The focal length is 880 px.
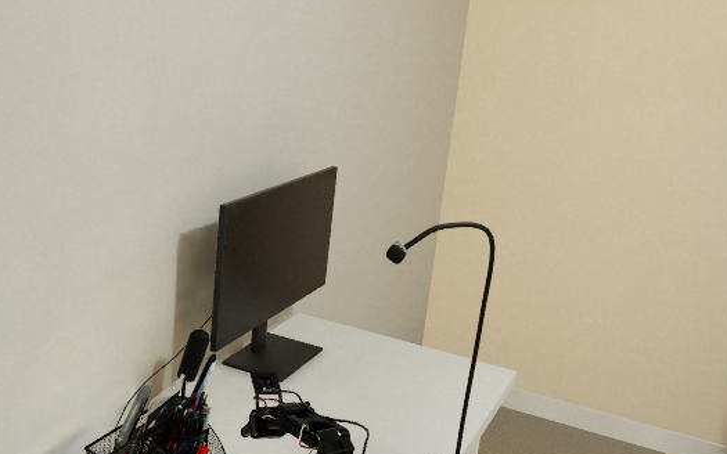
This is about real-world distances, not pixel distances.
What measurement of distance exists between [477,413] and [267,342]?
0.546m

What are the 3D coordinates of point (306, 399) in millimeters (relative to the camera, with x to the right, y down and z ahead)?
(-124, 377, 1914)

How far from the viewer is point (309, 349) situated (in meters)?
2.144

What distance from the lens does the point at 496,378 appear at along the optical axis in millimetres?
2131

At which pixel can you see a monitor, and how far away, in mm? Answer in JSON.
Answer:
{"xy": [251, 267], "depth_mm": 1897}

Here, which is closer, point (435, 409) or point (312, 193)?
point (435, 409)

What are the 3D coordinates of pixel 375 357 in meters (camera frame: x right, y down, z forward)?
(0.031, 0.324, 2.168)

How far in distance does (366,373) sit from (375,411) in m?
0.190

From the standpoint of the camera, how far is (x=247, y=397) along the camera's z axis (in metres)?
1.889

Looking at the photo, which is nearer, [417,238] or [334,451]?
[334,451]

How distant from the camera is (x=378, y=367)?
2.115 metres

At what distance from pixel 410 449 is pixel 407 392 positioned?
253 millimetres

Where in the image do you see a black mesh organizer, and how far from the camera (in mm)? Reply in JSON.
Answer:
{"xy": [153, 451], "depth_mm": 1458}

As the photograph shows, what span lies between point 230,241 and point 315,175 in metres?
0.388

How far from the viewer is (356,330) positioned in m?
2.325

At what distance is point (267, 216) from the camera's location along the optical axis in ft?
6.301

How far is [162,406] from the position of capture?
1.510 m

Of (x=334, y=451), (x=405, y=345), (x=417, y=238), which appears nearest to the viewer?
(x=334, y=451)

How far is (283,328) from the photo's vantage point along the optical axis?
7.473 feet
